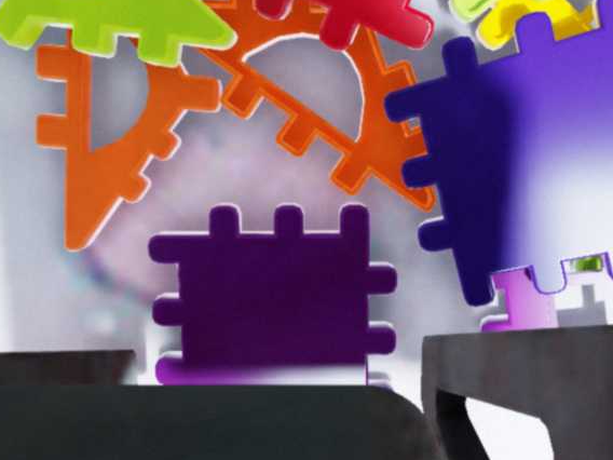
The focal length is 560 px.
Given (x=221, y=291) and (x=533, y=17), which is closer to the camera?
(x=533, y=17)

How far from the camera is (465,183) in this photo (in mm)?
112

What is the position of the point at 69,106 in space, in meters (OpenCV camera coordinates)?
(-0.049, -0.026, 0.116)

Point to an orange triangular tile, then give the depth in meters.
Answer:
[122, 176], 0.119 meters

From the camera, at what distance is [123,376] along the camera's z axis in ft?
0.37

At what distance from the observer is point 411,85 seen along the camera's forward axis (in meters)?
0.11

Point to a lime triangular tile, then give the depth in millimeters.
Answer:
(149, 13), 103 millimeters

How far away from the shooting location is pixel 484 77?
0.11 m

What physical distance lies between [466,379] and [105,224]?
0.08 meters

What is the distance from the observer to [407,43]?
0.344 ft

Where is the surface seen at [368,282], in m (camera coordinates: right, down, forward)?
(0.014, 0.011, 0.121)

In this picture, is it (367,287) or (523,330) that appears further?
(367,287)

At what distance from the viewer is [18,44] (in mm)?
111

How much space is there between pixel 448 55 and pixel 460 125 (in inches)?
0.54

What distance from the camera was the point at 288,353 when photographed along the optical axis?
0.12 m

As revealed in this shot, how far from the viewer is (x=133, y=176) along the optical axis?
0.12 m

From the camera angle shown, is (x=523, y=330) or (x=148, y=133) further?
(x=148, y=133)

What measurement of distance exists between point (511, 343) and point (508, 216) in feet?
0.16

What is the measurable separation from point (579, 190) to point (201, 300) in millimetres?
81
